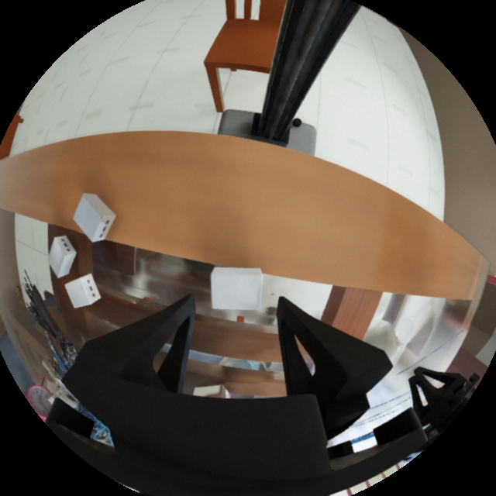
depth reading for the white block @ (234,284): 11.4 centimeters
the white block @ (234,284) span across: 3.2 centimeters
